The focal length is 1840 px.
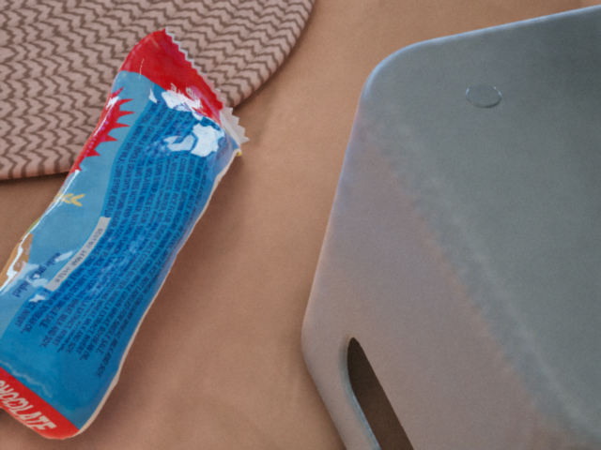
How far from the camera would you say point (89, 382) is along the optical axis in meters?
0.41

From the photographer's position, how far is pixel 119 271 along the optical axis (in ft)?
1.41

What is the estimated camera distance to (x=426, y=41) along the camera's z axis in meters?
0.40

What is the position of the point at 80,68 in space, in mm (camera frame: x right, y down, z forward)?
(-61, -43, 510)

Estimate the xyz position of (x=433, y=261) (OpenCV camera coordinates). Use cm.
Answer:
(2.6, 0.7, 36.5)

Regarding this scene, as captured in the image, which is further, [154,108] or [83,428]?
[154,108]

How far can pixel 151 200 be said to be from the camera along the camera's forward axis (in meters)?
0.45

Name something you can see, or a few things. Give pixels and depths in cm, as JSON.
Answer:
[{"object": "blue granola bar", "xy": [129, 225], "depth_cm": 44.3}]

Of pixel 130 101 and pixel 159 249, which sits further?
pixel 130 101

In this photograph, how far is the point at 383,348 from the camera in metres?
0.40

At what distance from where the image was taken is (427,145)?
0.38 meters

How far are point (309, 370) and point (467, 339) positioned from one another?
3.58 inches

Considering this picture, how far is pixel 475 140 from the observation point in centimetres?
37.8

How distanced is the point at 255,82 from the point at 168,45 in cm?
3.8

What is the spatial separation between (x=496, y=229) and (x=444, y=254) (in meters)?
0.01

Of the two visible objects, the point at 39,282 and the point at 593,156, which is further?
the point at 39,282

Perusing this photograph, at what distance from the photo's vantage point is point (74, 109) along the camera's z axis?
19.60 inches
